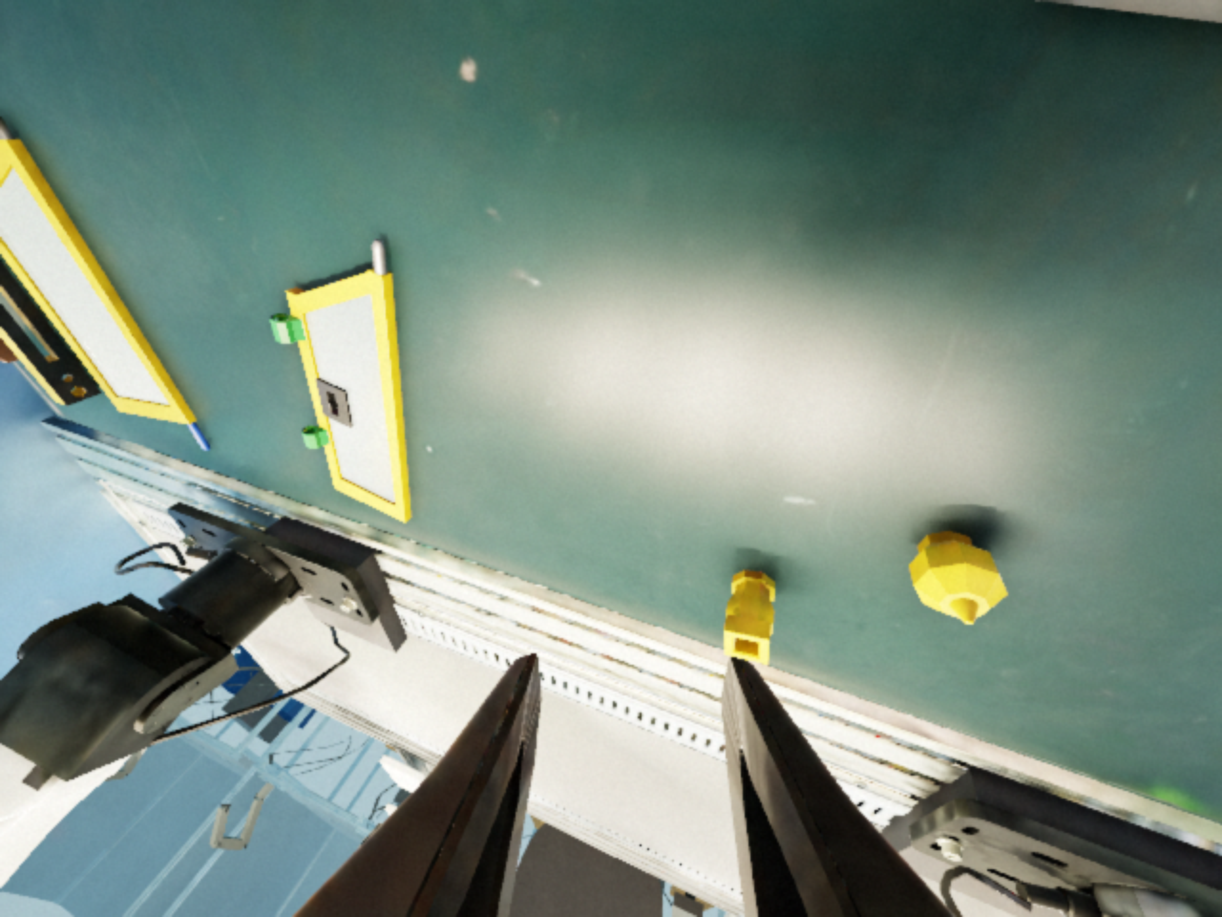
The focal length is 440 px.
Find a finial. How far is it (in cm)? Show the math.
Position in the image: (942, 574)
Edge pixels: (942, 611), (974, 546)
Size in the image = √((974 − 942)² + (611 − 546)²) = 72 px
Physical size ≈ 2.5 cm
Depth = focal length × physical size / size in the image = 440 × 2.5 / 72 = 15.3 cm
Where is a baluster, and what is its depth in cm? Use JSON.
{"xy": [755, 623], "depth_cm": 19.1}
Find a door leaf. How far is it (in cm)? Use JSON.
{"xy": [356, 404], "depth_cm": 23.9}
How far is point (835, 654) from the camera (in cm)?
23.0
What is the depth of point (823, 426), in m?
0.16
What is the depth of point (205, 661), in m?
0.30
